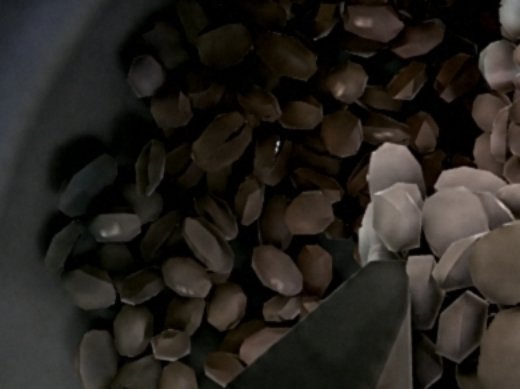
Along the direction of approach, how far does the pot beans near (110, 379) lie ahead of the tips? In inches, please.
Roughly 2.2 in.

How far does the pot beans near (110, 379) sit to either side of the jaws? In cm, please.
6.0 cm left or so.

